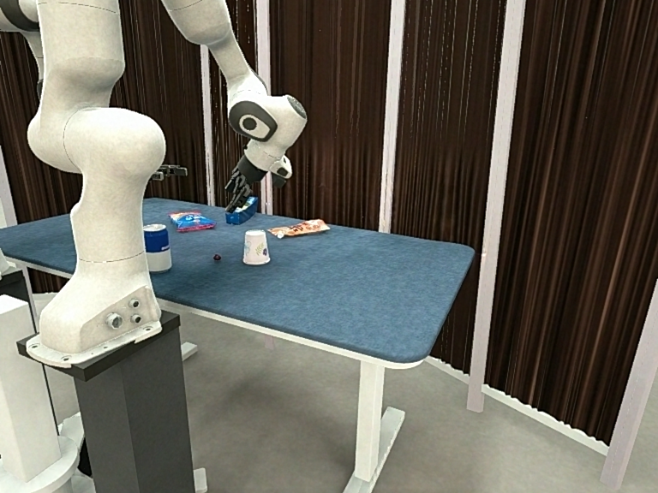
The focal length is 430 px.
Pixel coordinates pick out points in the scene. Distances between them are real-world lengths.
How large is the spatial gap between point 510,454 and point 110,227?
146.4 centimetres

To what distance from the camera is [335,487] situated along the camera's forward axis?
4.370ft

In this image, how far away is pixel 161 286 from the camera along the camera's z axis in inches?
39.65

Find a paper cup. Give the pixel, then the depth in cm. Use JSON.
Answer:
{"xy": [254, 252], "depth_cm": 114.8}

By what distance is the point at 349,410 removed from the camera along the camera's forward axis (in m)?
1.671

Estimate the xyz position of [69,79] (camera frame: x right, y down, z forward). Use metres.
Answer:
(-0.392, -0.253, 0.643)

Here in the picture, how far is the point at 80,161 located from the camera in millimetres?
658

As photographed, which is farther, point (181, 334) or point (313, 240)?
point (181, 334)

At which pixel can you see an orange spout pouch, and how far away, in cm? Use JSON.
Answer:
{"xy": [308, 228], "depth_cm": 143.7}

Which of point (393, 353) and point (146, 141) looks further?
point (393, 353)

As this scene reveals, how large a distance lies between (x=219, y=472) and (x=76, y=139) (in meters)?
1.154

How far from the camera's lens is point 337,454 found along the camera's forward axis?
1460 mm

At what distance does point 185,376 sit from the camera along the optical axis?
6.088 feet

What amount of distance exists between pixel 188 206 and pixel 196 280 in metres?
0.819

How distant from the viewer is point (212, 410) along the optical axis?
5.423ft

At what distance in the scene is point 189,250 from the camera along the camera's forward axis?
125.6 cm

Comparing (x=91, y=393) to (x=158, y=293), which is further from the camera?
(x=158, y=293)

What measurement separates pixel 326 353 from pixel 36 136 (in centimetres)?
159.4

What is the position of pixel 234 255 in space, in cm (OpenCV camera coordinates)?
(-27.2, 2.6, 122.2)
